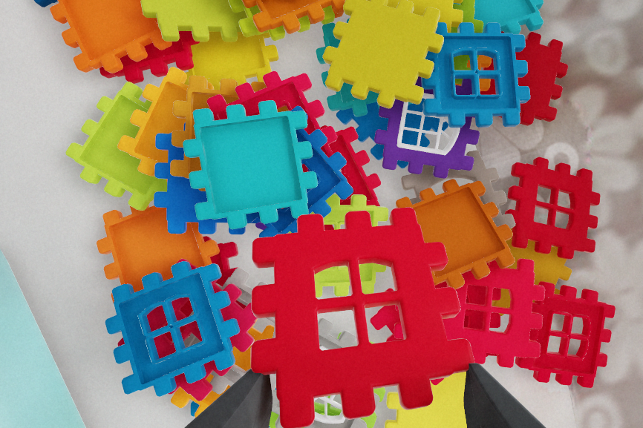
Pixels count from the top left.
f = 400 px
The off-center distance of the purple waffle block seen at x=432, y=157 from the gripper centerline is 3.3 cm to the right.
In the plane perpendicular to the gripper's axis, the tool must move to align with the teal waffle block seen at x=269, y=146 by 4.7 cm to the left and 3.8 cm up.
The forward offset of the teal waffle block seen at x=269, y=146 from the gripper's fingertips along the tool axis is 10.3 cm.
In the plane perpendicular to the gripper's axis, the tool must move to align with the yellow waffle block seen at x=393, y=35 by 1.2 cm to the right and 8.7 cm up.
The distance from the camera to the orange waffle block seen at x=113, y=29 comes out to 20.8 cm.
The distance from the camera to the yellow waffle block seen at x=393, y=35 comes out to 20.1 cm.
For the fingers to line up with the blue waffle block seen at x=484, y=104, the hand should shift 5.8 cm to the right.
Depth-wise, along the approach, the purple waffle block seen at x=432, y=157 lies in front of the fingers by 13.0 cm.
